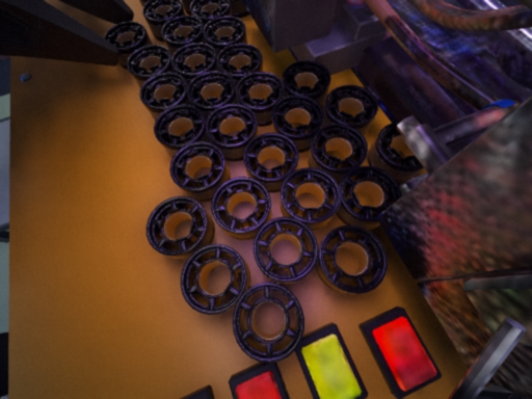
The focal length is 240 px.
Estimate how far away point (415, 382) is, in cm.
8.2
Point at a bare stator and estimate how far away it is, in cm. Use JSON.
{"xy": [188, 115], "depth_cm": 12.2}
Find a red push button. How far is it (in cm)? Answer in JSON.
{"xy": [408, 356], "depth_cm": 8.4}
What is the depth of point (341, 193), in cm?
10.1
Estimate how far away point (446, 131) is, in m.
0.07
